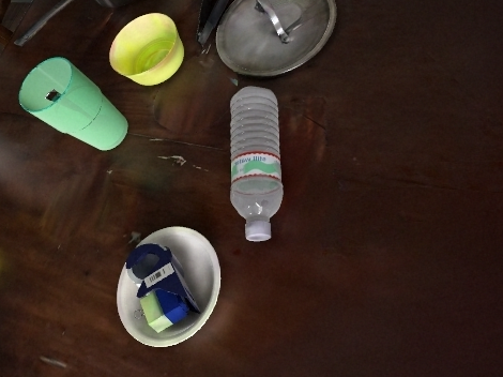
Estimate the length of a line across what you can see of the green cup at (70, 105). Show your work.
Real span ≈ 15.5 cm
Endpoints: (31, 71), (117, 145)
Apparent span = sqrt((117 - 31)^2 + (145 - 71)^2) = 113 px
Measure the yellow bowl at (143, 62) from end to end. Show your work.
Real span ≈ 11.8 cm
Endpoints: (113, 68), (178, 35)
Apparent span = sqrt((178 - 113)^2 + (68 - 35)^2) = 73 px
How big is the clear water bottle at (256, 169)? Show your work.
Real span ≈ 17.1 cm
Endpoints: (256, 86), (256, 220)
Apparent span = 220 - 86 = 134 px
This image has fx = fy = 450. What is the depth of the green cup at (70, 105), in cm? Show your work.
Distance from the camera = focal length * real span / apparent span = 450 * 15.5 / 113 = 61.7 cm
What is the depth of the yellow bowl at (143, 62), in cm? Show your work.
Distance from the camera = focal length * real span / apparent span = 450 * 11.8 / 73 = 72.7 cm
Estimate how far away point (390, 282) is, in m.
0.49
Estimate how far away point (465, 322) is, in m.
0.45
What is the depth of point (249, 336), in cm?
50.9
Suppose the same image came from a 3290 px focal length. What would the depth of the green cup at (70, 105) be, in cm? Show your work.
Distance from the camera = focal length * real span / apparent span = 3290 * 15.5 / 113 = 451.3 cm
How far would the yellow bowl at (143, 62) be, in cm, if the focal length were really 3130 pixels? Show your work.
Distance from the camera = focal length * real span / apparent span = 3130 * 11.8 / 73 = 505.9 cm
